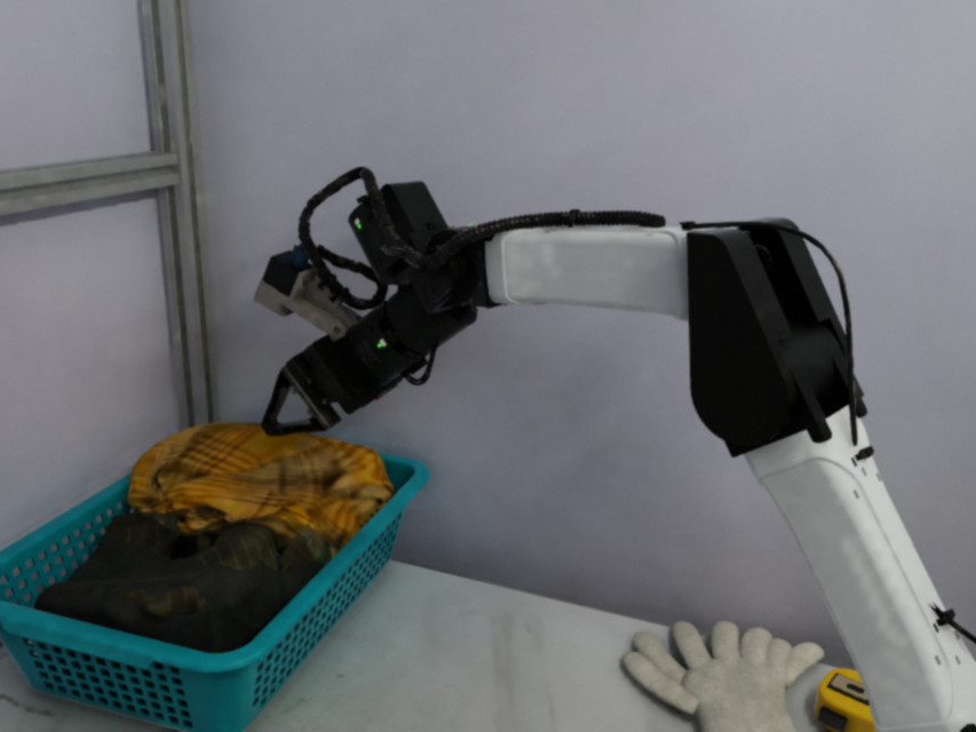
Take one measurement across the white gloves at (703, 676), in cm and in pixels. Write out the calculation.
True span ~ 14.5 cm
Opposite edges: (633, 676), (798, 676)
Span in the image = 798 - 633 = 165 px
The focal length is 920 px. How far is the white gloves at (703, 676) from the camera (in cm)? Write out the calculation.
Distance = focal length * true span / span in the image = 920 * 14.5 / 165 = 80.8 cm
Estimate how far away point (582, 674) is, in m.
0.788
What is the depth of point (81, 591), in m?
0.669
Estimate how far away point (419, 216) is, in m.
0.730
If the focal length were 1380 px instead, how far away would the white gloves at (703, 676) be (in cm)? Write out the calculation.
Distance = focal length * true span / span in the image = 1380 * 14.5 / 165 = 121.3 cm
